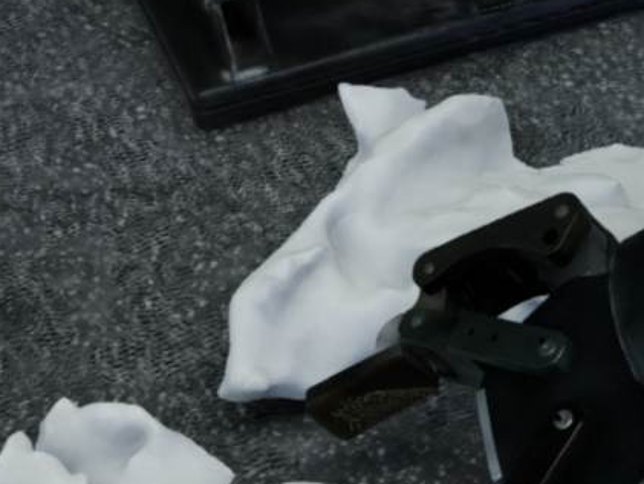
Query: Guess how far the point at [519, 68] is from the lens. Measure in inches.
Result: Roughly 26.9 inches.
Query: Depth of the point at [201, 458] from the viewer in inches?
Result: Approximately 19.9 inches.
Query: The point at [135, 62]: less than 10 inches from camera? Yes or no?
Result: No
